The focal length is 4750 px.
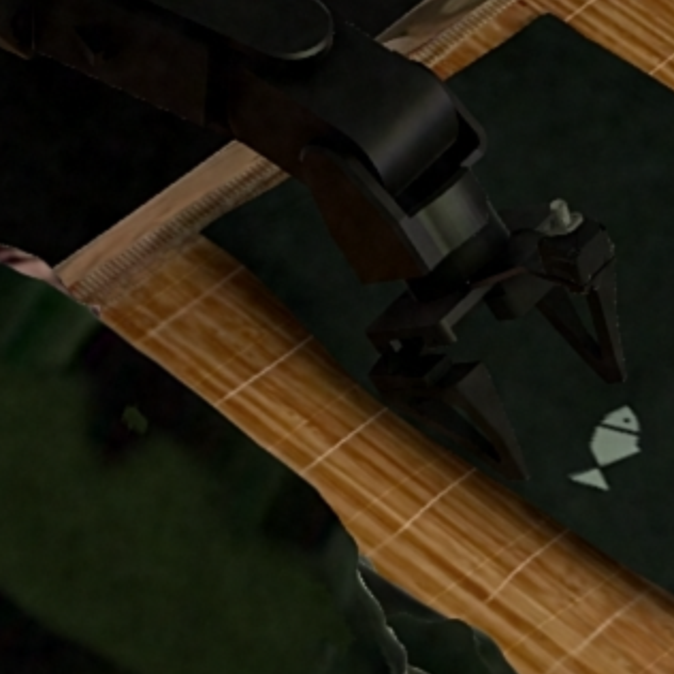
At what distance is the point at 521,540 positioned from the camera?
2.414 meters

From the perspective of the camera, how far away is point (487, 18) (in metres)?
2.653

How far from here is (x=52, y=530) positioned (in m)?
1.951

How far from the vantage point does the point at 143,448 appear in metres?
1.933

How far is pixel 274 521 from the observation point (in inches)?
74.68

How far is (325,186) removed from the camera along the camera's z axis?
2.302 m

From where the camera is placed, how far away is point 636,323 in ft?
8.192

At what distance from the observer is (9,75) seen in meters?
2.983

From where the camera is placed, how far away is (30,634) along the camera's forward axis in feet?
6.359
